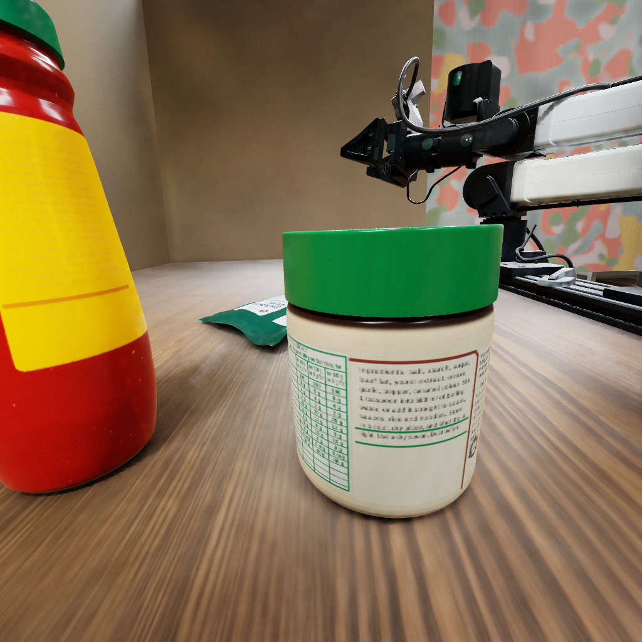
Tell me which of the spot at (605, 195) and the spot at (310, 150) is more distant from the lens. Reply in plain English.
The spot at (310, 150) is the farther one.
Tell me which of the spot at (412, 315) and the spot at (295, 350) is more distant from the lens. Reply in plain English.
The spot at (295, 350) is the farther one.
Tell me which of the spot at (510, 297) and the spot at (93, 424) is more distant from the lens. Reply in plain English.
The spot at (510, 297) is the farther one.
